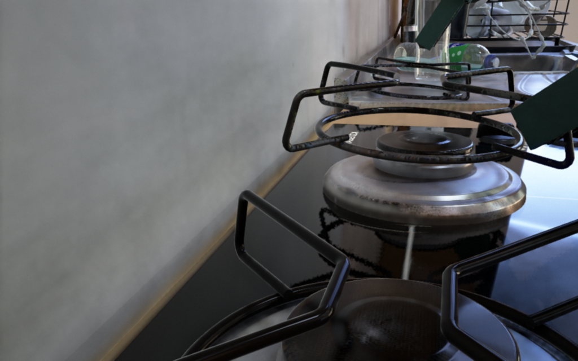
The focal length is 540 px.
Can you tell how far the black wire stove rack at (331, 300) is from the camera (m)? Just the number.
=> 0.142
How much farther off is the point at (425, 312) than the point at (240, 343) (m)? Just the number.
=> 0.033
distance from camera to the point at (380, 161) (m)? Just the number.
=> 0.359
Please report the distance between the lens and the point at (418, 131). [m] Just the number.
=> 0.390
Please tell me the depth of the point at (476, 249) as seen from the camera. [m] Just the number.
=> 0.282
what is distance between the point at (285, 266) and the black wire stove rack at (331, 300)
[m] Just the number.
=> 0.128
